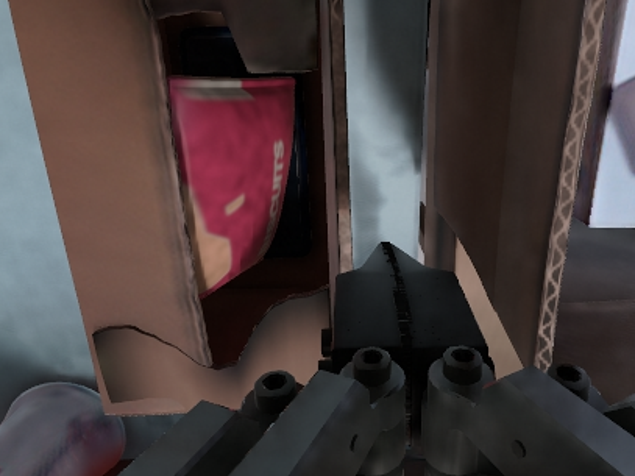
Query: Estimate how far from the lens the point at column 281, row 347 is. Give it in inches. Digits only.
Result: 9.0
Query: Is the point at column 470, row 320 more distant from the camera than 8in? Answer yes or no.
Result: No
Query: Who's closer to the camera, the point at column 200, row 334 or the point at column 604, row 450?
Result: point at column 604, row 450
Query: What depth would a depth sensor at the camera report for the point at column 139, row 100, in inches? Digits only.
Result: 7.4
Query: The point at column 148, row 102 closer than the point at column 74, row 448? Answer yes or no.
Result: Yes
Query: Distance of the point at column 148, row 102 relative to the point at column 74, row 448, in inches? Digits only.
Result: 11.7
